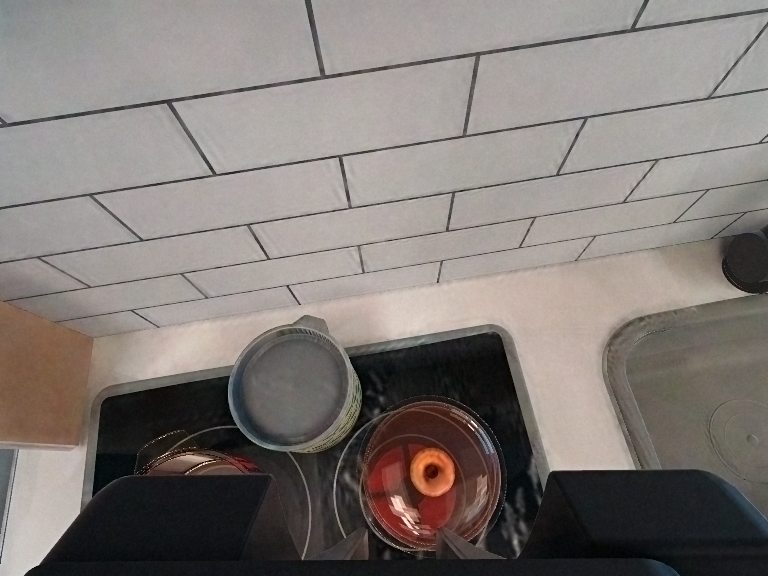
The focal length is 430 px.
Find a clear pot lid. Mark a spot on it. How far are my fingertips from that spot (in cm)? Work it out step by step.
Where the fingertips would meet: pixel (401, 538), depth ≈ 14.6 cm
Clear pot lid: pixel (409, 496), depth ≈ 23.8 cm
Ahead = object depth - fingertip depth = 23.8 - 14.6 = 9.2 cm
Right of the fingertips ≈ 0.8 cm
Down from the fingertips ≈ 3.0 cm
Total distance = sqrt(ahead^2 + right^2 + down^2) = sqrt(9.2^2 + 0.8^2 + 3.0^2) = 9.7 cm
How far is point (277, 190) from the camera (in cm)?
18.4
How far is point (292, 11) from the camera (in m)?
0.115
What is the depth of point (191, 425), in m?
0.274
